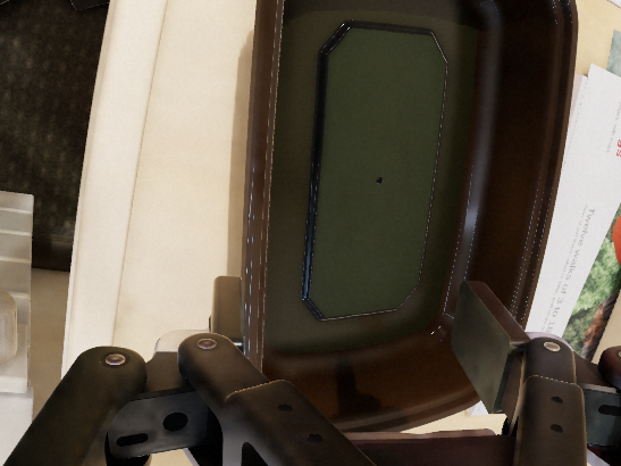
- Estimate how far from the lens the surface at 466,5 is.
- 25.7 cm
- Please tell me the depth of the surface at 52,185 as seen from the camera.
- 87.2 cm
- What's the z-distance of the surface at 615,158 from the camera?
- 32.7 cm
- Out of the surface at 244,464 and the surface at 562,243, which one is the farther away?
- The surface at 562,243
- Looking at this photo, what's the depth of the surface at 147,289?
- 24.1 cm
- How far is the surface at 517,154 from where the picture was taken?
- 26.8 cm
